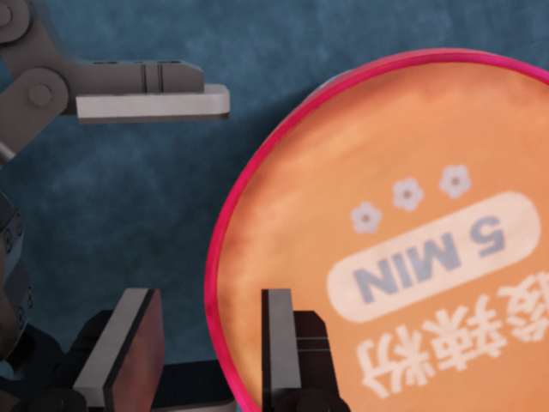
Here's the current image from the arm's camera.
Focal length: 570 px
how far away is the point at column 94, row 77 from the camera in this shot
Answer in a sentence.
Looking through the camera, the point at column 94, row 77 is about 139 millimeters away.
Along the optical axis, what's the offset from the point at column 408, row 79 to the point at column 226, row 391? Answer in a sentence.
The camera's distance to the point at column 226, row 391 is greater than its distance to the point at column 408, row 79 by 52 millimeters.
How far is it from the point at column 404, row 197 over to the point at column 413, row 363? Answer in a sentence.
A string stretched from the point at column 404, row 197 to the point at column 413, row 363 would measure 47 millimeters.
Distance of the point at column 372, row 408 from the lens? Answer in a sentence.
From the lens, the point at column 372, row 408 is about 154 millimeters away.
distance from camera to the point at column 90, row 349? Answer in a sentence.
Seen from the camera, the point at column 90, row 349 lies at a depth of 112 millimeters.
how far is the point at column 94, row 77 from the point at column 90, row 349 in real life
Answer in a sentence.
The real-world distance between the point at column 90, row 349 and the point at column 94, row 77 is approximately 66 millimeters.
